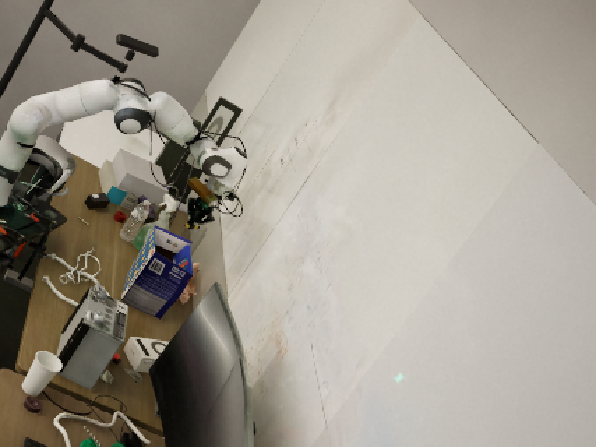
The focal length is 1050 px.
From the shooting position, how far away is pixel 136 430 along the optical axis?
10.253 ft

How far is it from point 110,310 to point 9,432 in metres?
0.567

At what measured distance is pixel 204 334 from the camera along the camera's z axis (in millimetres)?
2958

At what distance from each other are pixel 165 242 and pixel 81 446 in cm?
121.1

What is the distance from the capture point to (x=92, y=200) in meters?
4.335

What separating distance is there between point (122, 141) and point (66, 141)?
0.465 meters

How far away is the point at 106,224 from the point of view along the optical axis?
432.0 cm

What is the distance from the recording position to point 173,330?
12.729 ft

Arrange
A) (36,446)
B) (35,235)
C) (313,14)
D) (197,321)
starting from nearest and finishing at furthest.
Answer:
(36,446), (197,321), (35,235), (313,14)

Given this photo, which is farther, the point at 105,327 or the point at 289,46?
the point at 289,46

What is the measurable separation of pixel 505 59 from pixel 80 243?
1.982 meters

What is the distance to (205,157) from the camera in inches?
146.88

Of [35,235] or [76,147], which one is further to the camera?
[76,147]

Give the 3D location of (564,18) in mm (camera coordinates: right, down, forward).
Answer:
(640, -491, 2517)

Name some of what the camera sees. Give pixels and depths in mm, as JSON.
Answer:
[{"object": "white cup", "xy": [34, 379], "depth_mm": 3010}, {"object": "monitor", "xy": [187, 390], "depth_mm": 2897}, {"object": "blue box", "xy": [152, 281], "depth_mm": 3820}, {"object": "grey case", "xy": [83, 354], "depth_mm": 3180}]

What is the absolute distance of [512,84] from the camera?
259.2 centimetres

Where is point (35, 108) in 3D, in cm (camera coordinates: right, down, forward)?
(-86.6, -38.0, 344.1)

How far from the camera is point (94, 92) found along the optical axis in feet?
11.275
